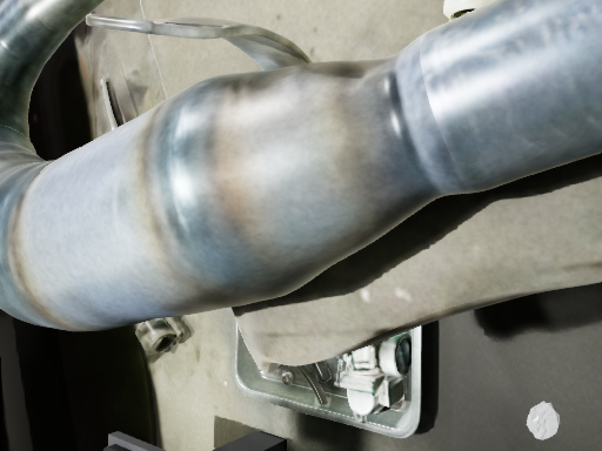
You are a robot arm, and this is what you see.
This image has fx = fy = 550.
Prompt: How far does the spot at pixel (497, 28) lie from the point of view of this shot (mm)? Leave out the unit.
Response: 158

Prompt: How far does the spot at pixel (447, 291) lie from the point of view of this shot (mm)? Leave out the unit.
Response: 231

Prompt: How far does the spot at pixel (476, 170) lie from the point of view of this shot (mm)? Leave out the unit.
Response: 172

Prompt: How far does the spot at pixel (12, 193) lie from the point of view of this shot (mm)? Leave out the unit.
Response: 266

Prompt: How far does the spot at pixel (409, 114) lie from the point of view of this shot (mm)? Leave out the unit.
Response: 173

Prompt: How far does the spot at pixel (187, 60) lie from the point of view of this shot (mm)? Leave out the unit.
Response: 331

Prompt: How far away from the viewer does the spot at pixel (343, 282) sit (mm)? Leave out the unit.
Response: 253

